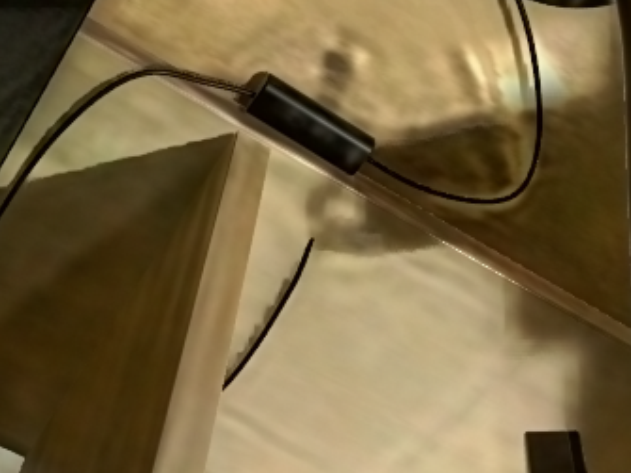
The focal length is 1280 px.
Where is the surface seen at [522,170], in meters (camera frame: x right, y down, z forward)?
(0.099, -0.031, 0.609)

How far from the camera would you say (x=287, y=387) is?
2.194 feet

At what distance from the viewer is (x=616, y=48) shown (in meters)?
0.572

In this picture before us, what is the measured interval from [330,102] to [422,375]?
155mm

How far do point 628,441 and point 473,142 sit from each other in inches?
7.60

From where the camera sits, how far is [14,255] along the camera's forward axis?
63.6 centimetres

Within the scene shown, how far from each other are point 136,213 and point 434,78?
0.155 metres

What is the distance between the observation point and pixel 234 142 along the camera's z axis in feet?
1.902

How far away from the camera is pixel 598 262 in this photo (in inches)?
24.98

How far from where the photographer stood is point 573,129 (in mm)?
595

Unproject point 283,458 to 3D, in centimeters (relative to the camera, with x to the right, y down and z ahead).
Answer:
(-1.7, 12.2, 69.7)

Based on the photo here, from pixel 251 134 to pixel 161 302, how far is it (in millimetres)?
93

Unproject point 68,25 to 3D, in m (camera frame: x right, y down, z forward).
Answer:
(-0.105, -0.090, 0.560)

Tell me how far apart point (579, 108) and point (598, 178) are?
3.9cm

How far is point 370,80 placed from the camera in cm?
59.0

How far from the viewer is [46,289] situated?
2.118 ft

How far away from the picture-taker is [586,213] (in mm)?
619
